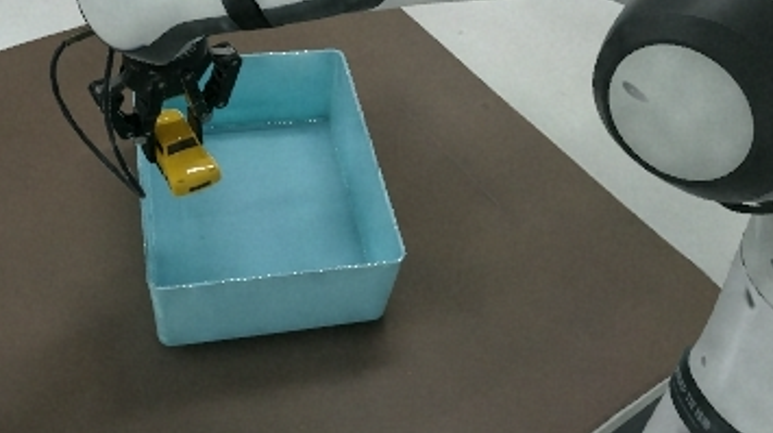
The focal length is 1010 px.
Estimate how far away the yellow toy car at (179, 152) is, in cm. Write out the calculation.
Actual span ≈ 4.5 cm
Edge pixels: (156, 165), (199, 141)
Span in the image = √((199 − 156)² + (165 − 141)²) = 49 px
Distance = focal length × actual span ÷ span in the image = 1010 × 4.5 ÷ 49 = 92.8 cm
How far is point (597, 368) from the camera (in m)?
1.01
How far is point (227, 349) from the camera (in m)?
0.98
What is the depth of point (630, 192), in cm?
121.4
